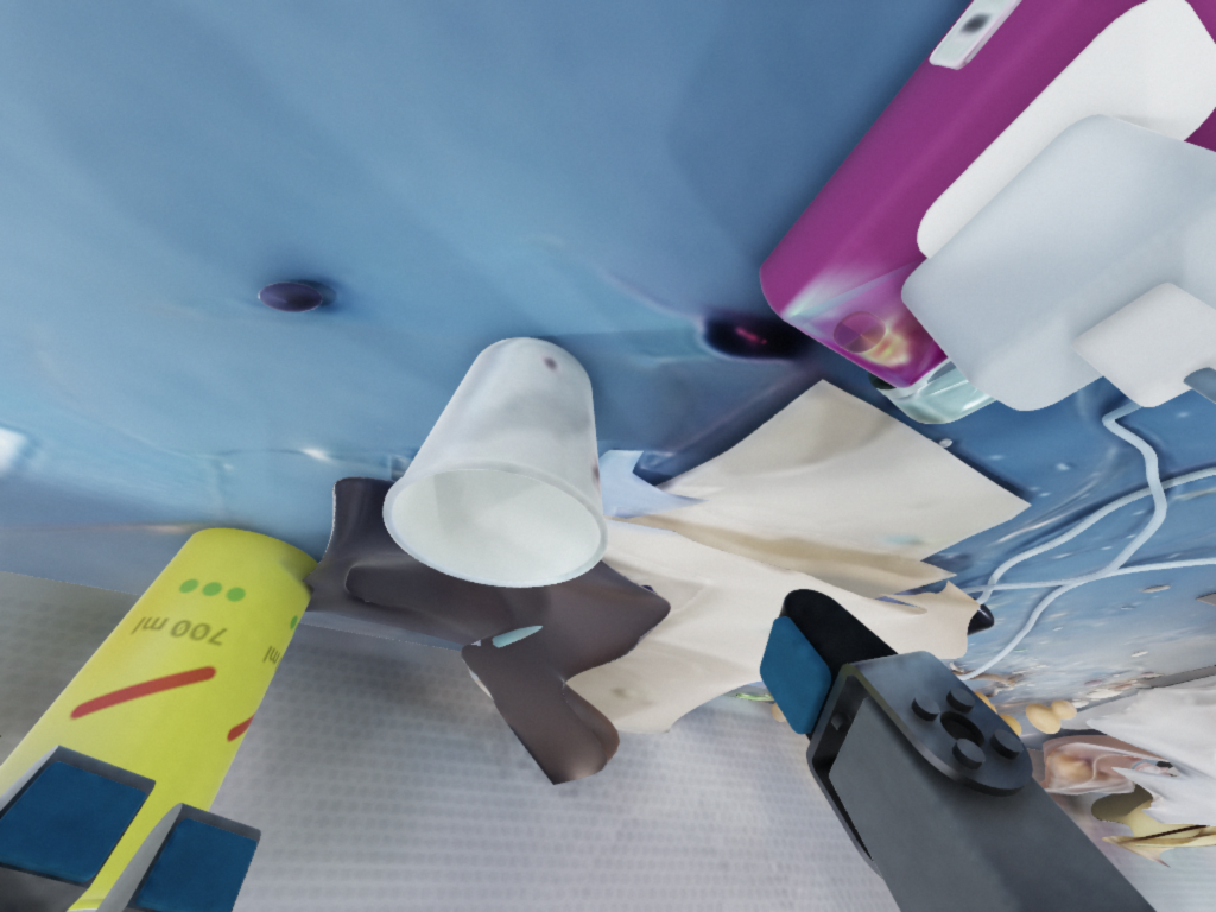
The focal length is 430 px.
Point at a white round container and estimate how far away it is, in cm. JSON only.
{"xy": [526, 403], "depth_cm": 14.0}
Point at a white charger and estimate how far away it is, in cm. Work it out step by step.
Location: (1045, 293)
Endpoints: (1058, 134), (1058, 401)
Apparent span = 401 − 134 = 267 px
Physical span ≈ 5.8 cm
Distance from the camera = focal length × physical span / apparent span = 430 × 5.8 / 267 = 9.3 cm
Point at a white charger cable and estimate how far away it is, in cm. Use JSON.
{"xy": [994, 581], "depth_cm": 28.9}
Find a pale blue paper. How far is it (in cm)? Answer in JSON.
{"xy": [614, 464], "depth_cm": 22.5}
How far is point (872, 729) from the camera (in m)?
0.083
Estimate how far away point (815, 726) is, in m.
0.099
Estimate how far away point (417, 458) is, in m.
0.130
